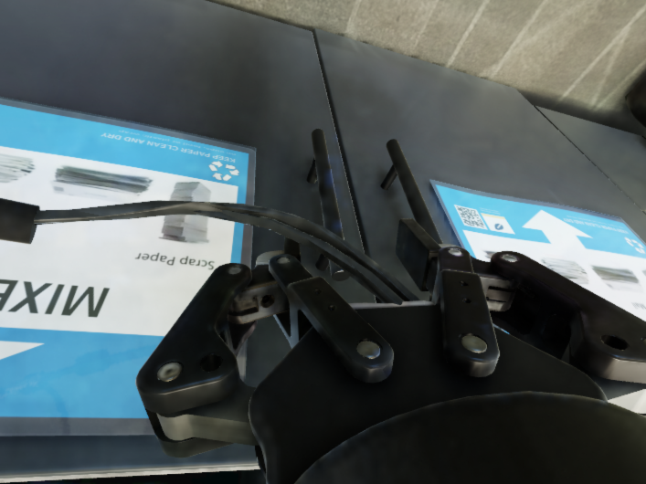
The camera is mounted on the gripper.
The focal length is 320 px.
<question>Along the viewing direction, how far away is the drawer near (625, 169)? Measure in m. Number only.</question>
<answer>0.599</answer>
<question>Along the viewing direction, how far away is the point at (584, 391)? Measure in m. Number only.</question>
<answer>0.077</answer>
<question>Along the viewing direction, how far away is the point at (60, 318)? Measure in m. Number only.</question>
<answer>0.151</answer>
